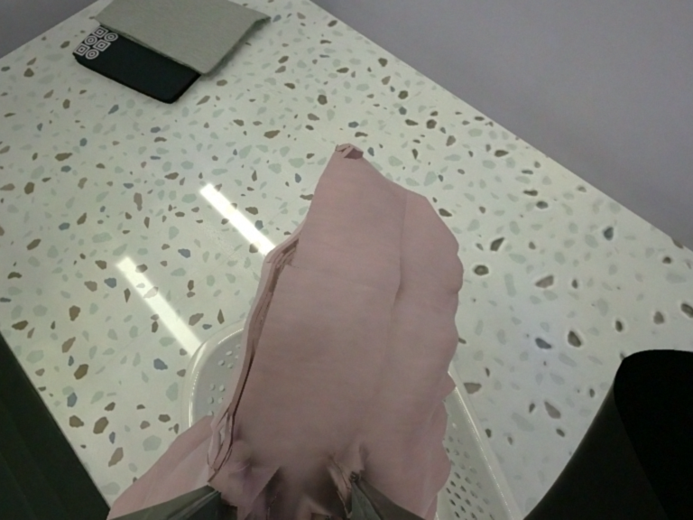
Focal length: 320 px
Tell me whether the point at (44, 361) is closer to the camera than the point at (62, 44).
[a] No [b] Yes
b
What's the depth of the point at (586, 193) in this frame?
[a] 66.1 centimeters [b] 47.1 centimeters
b
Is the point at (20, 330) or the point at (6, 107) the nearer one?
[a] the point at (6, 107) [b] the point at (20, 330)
b
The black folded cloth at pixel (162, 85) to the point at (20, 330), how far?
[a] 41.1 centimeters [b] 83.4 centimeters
a
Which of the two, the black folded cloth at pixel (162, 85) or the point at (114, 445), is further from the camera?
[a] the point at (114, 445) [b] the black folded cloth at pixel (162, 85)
b
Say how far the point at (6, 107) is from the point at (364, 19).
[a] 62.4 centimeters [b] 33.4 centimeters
a
